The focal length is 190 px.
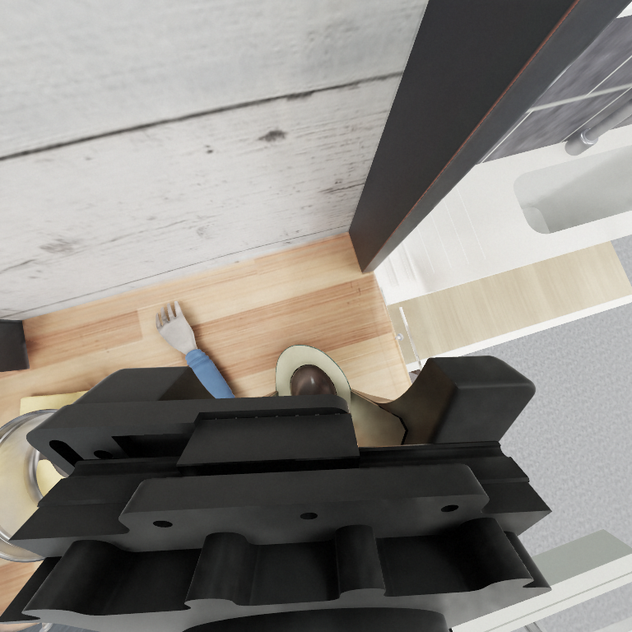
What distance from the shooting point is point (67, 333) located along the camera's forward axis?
0.581 feet

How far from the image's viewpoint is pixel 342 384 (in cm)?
13.8

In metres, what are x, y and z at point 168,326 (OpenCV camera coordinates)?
(-0.133, 0.009, 0.168)

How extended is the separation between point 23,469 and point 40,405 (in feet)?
0.16

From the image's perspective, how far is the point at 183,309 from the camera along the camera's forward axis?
7.16 inches

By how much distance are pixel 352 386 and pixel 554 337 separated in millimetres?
1166

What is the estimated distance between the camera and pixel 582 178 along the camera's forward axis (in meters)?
0.25

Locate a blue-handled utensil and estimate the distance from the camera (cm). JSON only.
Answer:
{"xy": [177, 328], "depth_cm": 16.8}

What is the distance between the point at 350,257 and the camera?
191 mm

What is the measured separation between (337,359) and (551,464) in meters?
1.21

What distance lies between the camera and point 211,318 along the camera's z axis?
0.18 m

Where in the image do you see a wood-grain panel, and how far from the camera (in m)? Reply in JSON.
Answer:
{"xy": [577, 313], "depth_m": 0.313}

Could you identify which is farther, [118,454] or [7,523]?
[7,523]

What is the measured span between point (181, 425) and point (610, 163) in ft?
1.59

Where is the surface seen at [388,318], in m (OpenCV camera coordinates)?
(0.071, 0.003, 0.185)

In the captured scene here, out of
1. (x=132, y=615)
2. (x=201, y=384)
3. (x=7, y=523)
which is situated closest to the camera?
(x=132, y=615)

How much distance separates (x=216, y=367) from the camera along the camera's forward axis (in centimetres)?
17.2

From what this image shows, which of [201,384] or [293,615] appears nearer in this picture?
[293,615]

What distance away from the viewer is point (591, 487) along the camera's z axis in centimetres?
74.1
